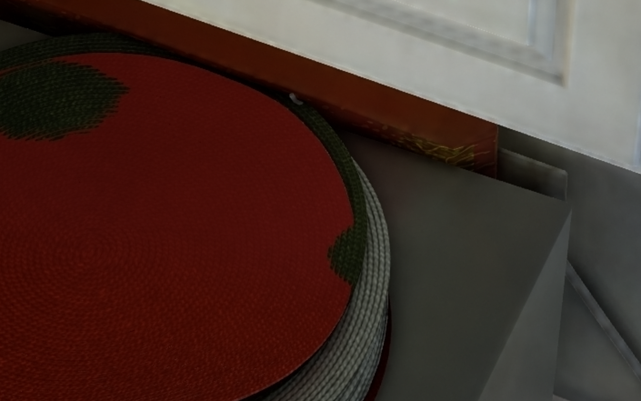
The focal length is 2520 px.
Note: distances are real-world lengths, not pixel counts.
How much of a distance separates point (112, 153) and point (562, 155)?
0.33 metres

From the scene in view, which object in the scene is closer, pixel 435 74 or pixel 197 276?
pixel 435 74

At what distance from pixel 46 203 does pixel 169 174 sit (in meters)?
0.09

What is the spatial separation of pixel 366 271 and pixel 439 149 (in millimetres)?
127

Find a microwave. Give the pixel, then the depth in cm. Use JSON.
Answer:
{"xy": [468, 337], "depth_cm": 173.4}

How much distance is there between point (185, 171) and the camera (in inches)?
71.39

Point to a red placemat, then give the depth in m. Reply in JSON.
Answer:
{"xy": [238, 212], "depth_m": 1.788}

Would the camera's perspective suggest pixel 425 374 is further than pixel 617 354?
No

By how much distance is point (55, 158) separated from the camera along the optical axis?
1.82 meters

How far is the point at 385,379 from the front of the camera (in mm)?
1712

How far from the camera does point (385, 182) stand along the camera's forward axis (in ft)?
5.99

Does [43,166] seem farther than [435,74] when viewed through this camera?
Yes

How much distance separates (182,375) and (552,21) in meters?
0.50

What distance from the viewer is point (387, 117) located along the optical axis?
6.019ft

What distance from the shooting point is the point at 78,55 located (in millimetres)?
1882

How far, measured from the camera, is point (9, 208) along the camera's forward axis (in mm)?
1794

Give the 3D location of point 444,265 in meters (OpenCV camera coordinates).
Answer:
(0.087, 0.045, 1.775)

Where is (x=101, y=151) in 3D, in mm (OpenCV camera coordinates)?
(-159, -36, 1827)

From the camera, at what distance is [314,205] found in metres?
1.79
